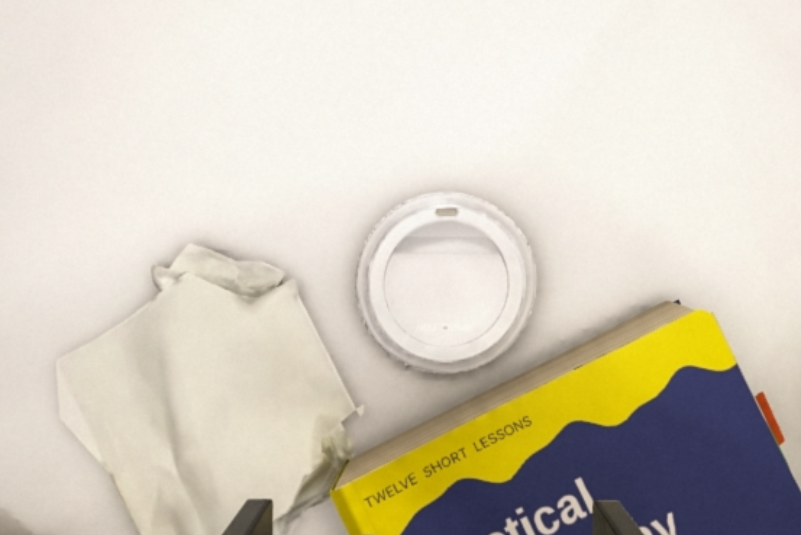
Q: Can I get the width of the white cup lid at (x=455, y=306)?
1. 1.8in
2. 6.8in
3. 3.5in
4. 0.9in
A: 3. 3.5in
Q: What's the distance from my viewpoint to the white crumpled napkin?
1. 38.0in
2. 26.1in
3. 17.9in
4. 12.3in
A: 4. 12.3in
